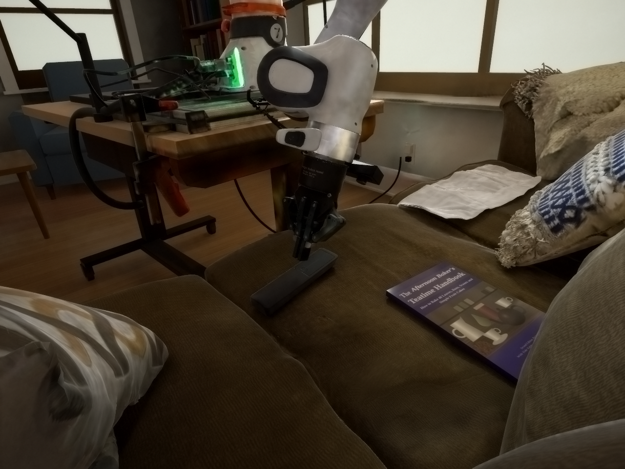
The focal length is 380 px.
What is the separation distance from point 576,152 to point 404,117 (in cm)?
122.9

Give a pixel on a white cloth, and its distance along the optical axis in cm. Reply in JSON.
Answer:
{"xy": [493, 189], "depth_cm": 100.9}

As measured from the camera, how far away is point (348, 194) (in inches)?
98.00

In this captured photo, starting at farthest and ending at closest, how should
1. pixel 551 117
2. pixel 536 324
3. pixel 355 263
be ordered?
pixel 551 117, pixel 355 263, pixel 536 324

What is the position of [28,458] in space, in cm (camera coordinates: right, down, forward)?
(-10.7, 8.4, 14.1)

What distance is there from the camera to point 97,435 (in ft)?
0.80

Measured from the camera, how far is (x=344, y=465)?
381 millimetres

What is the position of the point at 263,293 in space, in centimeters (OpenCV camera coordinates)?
(-8.2, 9.9, 62.9)

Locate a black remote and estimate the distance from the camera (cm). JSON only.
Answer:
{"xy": [305, 277], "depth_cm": 66.2}

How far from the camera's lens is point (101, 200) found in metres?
1.11

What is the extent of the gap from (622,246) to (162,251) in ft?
5.32

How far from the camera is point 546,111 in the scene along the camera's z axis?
116.0 cm

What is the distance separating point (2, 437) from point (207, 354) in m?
0.41

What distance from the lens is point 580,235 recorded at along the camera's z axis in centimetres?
61.6

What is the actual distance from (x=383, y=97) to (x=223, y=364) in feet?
7.02

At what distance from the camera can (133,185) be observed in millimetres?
1637

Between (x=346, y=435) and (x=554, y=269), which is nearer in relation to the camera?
(x=346, y=435)

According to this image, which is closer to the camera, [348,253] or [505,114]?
[348,253]

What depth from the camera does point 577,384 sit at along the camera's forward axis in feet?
0.90
